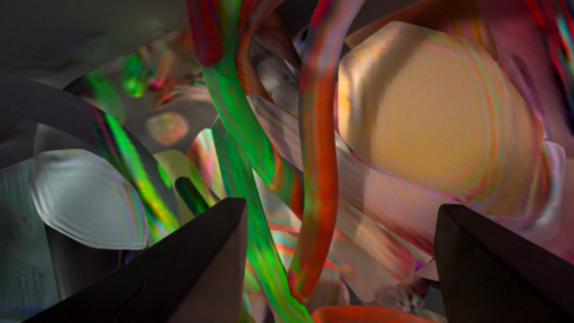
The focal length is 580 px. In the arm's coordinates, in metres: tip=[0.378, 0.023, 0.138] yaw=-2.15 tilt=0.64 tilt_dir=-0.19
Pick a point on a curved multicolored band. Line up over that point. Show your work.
Curved multicolored band: at (152, 185)
Spot straight below the gripper: (377, 240)
Offset right in the picture ≈ -0.058 m
Offset up in the picture ≈ 0.011 m
Picture right, in the arm's axes = (cos(yaw), sin(yaw)) = (cos(-2.15), sin(-2.15)) = (-0.547, -0.837)
Picture up, in the arm's axes = (-sin(yaw), cos(yaw)) = (0.837, -0.547)
Move = offset right × picture right + offset up × picture up = -0.058 × (-0.547, -0.837) + 0.011 × (0.837, -0.547) = (0.041, 0.043) m
Goal = tip + move = (0.378, 0.023) + (0.041, 0.043) = (0.419, 0.066) m
Distance to move = √(0.041² + 0.043²) = 0.059 m
Lined up before the move (within 0.02 m)? 0.059 ≥ 0.02, so no
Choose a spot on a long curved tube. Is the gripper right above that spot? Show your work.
Long curved tube: at (330, 21)
Spot straight below the gripper: (377, 240)
Offset right in the picture ≈ -0.004 m
Offset up in the picture ≈ 0.045 m
Picture right, in the arm's axes = (cos(yaw), sin(yaw)) = (cos(-2.15), sin(-2.15)) = (-0.547, -0.837)
Picture up, in the arm's axes = (-sin(yaw), cos(yaw)) = (0.837, -0.547)
Move = offset right × picture right + offset up × picture up = -0.004 × (-0.547, -0.837) + 0.045 × (0.837, -0.547) = (0.040, -0.021) m
Goal = tip + move = (0.378, 0.023) + (0.040, -0.021) = (0.418, 0.002) m
Distance to move = √(0.040² + (-0.021)²) = 0.045 m
Lined up (within 0.02 m)? 0.045 ≥ 0.02, so no
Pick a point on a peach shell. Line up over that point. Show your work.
Peach shell: at (412, 75)
Spot straight below the gripper: (377, 240)
Offset right in the picture ≈ 0.010 m
Offset up in the picture ≈ 0.047 m
Picture right, in the arm's axes = (cos(yaw), sin(yaw)) = (cos(-2.15), sin(-2.15)) = (-0.547, -0.837)
Picture up, in the arm's axes = (-sin(yaw), cos(yaw)) = (0.837, -0.547)
Move = offset right × picture right + offset up × picture up = 0.010 × (-0.547, -0.837) + 0.047 × (0.837, -0.547) = (0.034, -0.034) m
Goal = tip + move = (0.378, 0.023) + (0.034, -0.034) = (0.412, -0.011) m
Distance to move = √(0.034² + (-0.034)²) = 0.048 m
Lined up before the move (within 0.02 m)? 0.048 ≥ 0.02, so no
